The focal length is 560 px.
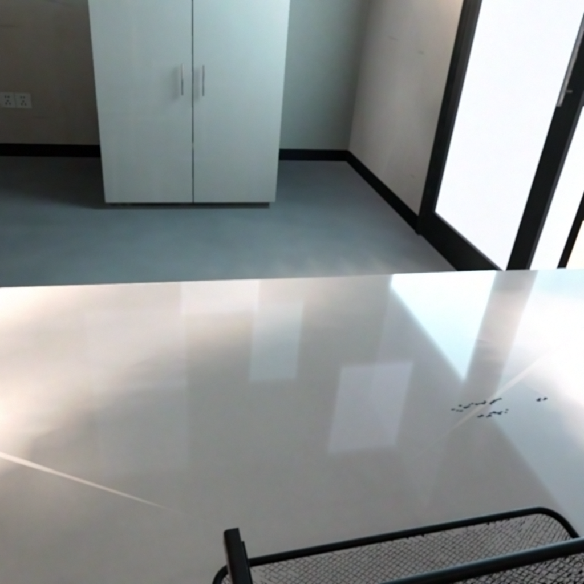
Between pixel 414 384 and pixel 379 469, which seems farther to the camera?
pixel 414 384

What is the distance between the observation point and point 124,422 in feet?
1.940

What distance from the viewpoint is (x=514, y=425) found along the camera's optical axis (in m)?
0.638

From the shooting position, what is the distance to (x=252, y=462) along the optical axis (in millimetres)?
558

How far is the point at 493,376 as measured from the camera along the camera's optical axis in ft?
2.349

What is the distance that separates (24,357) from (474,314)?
61.9cm

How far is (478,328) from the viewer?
814 millimetres

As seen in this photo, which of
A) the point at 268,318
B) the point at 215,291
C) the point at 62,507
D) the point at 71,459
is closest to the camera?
the point at 62,507

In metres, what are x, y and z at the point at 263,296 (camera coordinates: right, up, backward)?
(-0.042, -0.006, -0.842)

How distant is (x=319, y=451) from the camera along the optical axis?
57.8 centimetres

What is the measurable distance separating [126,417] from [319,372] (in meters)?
0.231

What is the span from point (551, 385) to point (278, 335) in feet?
1.155

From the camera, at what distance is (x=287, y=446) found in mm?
581

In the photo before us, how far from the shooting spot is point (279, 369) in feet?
2.269

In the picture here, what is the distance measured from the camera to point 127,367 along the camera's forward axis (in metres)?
0.670

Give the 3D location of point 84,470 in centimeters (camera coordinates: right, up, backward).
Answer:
(-19.6, -16.8, -53.2)

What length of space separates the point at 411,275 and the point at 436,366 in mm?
250

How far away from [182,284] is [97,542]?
0.442 m

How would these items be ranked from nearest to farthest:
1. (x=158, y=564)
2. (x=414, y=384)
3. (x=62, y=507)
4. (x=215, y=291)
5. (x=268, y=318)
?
1. (x=158, y=564)
2. (x=62, y=507)
3. (x=414, y=384)
4. (x=268, y=318)
5. (x=215, y=291)

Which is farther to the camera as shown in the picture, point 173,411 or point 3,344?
point 3,344

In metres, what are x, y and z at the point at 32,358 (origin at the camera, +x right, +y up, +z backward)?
(-0.308, -0.079, -0.670)

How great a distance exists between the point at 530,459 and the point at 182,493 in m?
0.360

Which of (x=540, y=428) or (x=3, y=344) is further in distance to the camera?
(x=3, y=344)
